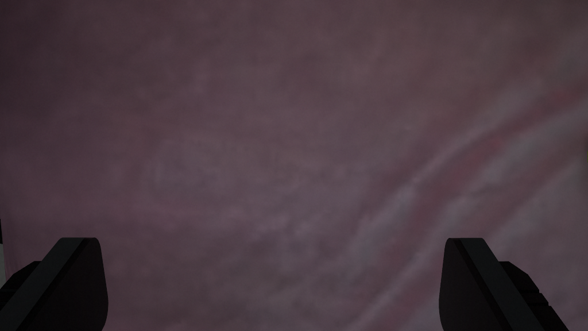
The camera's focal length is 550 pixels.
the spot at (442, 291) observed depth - 0.122 m
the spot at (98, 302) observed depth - 0.119 m
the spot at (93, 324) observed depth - 0.116 m
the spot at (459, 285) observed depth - 0.110 m
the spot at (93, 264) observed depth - 0.116 m
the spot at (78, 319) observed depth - 0.108 m
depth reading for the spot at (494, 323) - 0.090 m
